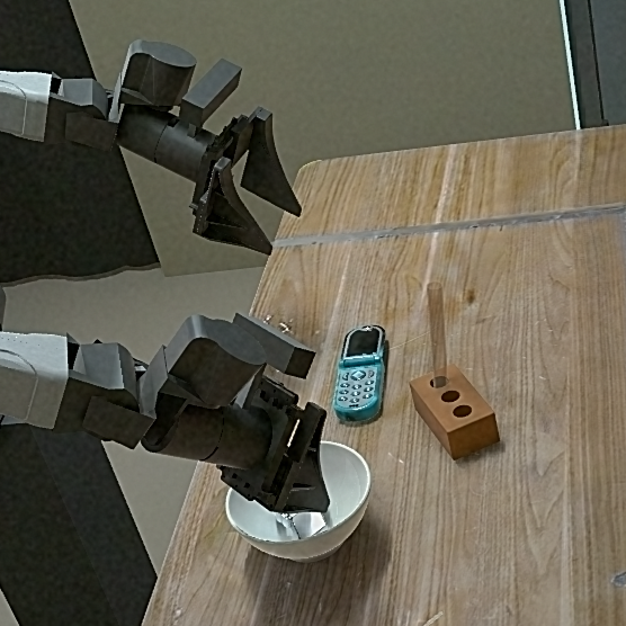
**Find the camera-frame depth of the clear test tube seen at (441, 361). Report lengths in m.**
1.39

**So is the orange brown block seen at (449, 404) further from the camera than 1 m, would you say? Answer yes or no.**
Yes.

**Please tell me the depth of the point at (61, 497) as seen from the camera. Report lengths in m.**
1.65

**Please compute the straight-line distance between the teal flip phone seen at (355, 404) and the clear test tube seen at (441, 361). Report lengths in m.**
0.11

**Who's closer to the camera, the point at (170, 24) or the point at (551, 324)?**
point at (551, 324)

